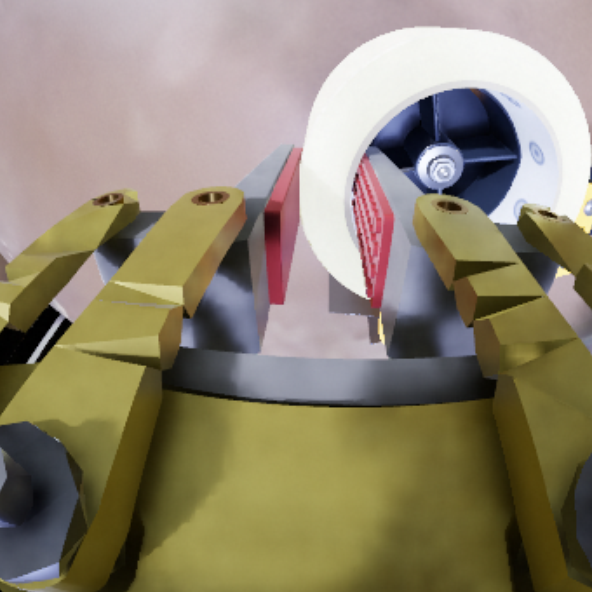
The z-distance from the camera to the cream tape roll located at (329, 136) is 8.1 cm.
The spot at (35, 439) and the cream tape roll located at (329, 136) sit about 8.9 cm from each other.
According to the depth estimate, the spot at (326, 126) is 7.9 cm from the camera.
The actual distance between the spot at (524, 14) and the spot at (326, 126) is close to 15.6 cm.
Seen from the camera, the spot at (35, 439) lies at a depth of 1.4 cm.
